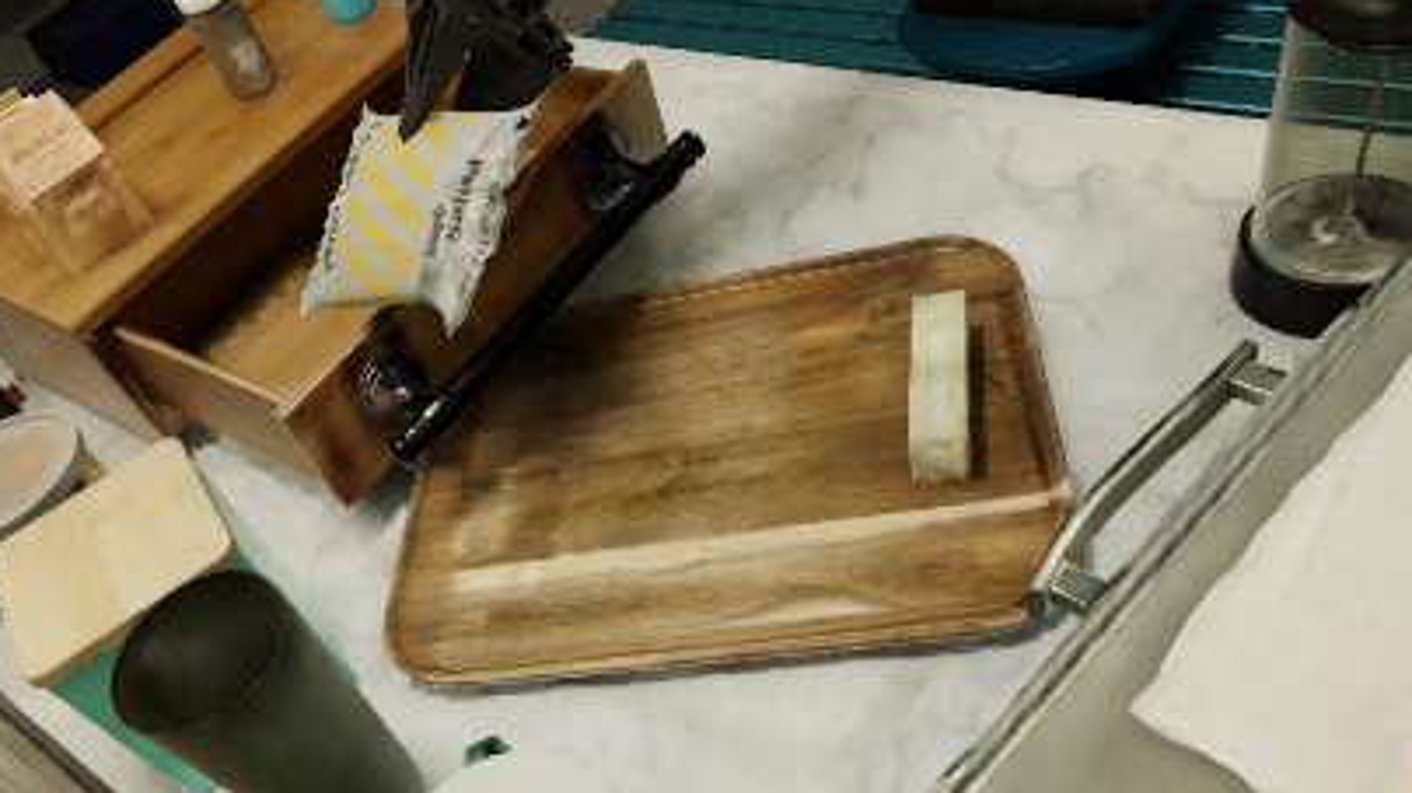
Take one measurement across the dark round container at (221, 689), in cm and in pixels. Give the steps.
True size ≈ 8.0 cm
Edge pixels: (227, 790), (325, 644)
Apparent size = √((325 - 227)² + (790 - 644)²) = 176 px
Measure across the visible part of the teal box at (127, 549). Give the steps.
True size ≈ 12.4 cm
Edge pixels: (7, 626), (213, 495)
Apparent size = √((213 - 7)² + (626 - 495)²) = 244 px
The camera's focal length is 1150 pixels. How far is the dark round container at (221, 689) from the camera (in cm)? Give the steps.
Depth = focal length × true size / apparent size = 1150 × 8.0 / 176 = 52.3 cm
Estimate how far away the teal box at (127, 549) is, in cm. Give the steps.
Depth = focal length × true size / apparent size = 1150 × 12.4 / 244 = 58.4 cm
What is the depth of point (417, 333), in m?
0.730
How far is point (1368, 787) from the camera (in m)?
0.280
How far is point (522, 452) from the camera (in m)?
0.758
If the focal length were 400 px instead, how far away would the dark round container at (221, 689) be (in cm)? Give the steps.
Depth = focal length × true size / apparent size = 400 × 8.0 / 176 = 18.2 cm
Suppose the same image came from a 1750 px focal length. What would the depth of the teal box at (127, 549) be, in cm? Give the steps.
Depth = focal length × true size / apparent size = 1750 × 12.4 / 244 = 88.9 cm
